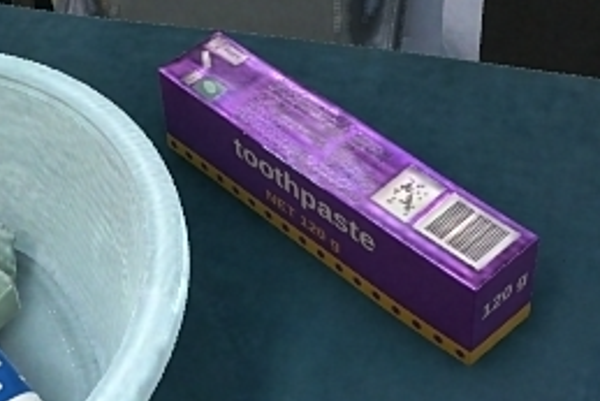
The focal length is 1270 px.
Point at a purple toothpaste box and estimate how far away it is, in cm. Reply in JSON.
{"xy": [362, 221], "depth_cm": 51.8}
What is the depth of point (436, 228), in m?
0.505
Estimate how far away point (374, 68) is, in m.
0.647
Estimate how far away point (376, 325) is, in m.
0.537
